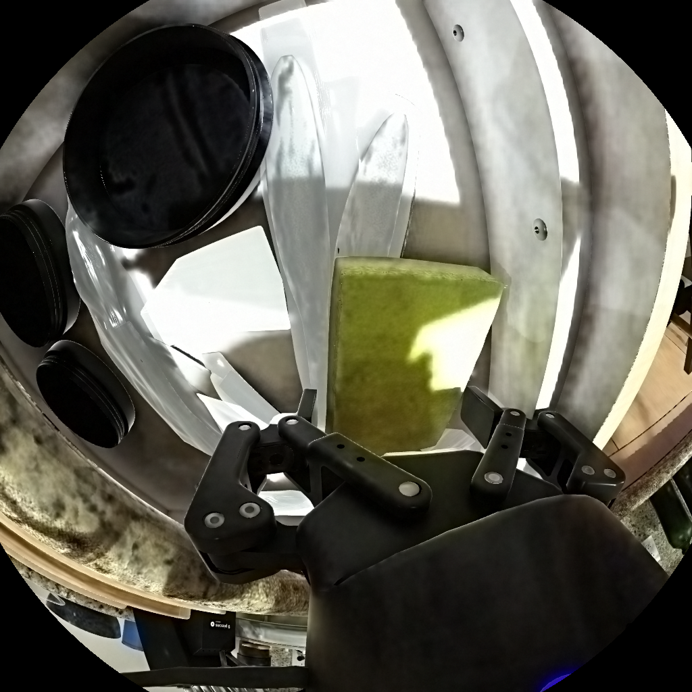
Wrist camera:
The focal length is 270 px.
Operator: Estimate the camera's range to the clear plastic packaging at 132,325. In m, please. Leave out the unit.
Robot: 0.117
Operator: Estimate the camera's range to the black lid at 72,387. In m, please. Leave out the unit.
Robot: 0.149
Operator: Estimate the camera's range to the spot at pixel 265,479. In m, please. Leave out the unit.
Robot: 0.102
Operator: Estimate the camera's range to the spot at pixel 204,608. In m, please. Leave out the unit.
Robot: 0.179
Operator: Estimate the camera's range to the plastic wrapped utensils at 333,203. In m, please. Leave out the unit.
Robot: 0.089
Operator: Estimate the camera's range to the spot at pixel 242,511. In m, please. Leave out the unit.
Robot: 0.057
